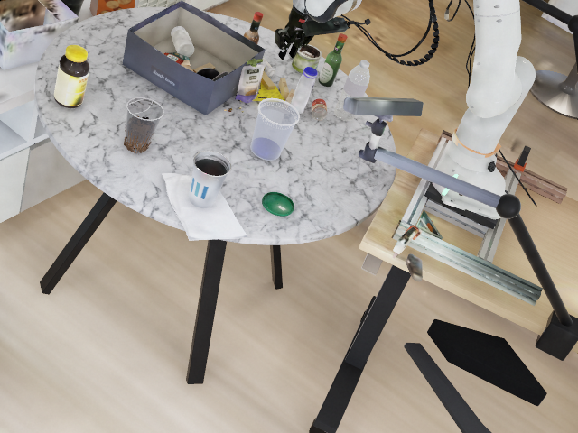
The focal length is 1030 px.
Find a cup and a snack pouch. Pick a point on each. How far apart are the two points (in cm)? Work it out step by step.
Cup: at (206, 163), depth ≈ 258.6 cm
Snack pouch: at (245, 87), depth ≈ 296.4 cm
Difference across the image ≈ 25.4 cm
Depth difference = 296.4 − 258.6 = 37.8 cm
Distance = √(difference across the image² + depth difference²) = √(25.4² + 37.8²) = 45.5 cm
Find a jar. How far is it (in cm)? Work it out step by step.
Pixel: (66, 87)
Opposite edges: (56, 79), (86, 85)
Size in the image = √((86 − 56)² + (85 − 79)²) = 31 px
True size ≈ 7.7 cm
Depth = focal length × true size ÷ size in the image = 1030 × 7.7 ÷ 31 = 255.8 cm
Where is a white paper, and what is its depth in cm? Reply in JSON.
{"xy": [210, 225], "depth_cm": 255.2}
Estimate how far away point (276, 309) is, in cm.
347.8
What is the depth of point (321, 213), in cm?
272.0
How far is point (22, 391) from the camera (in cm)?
293.5
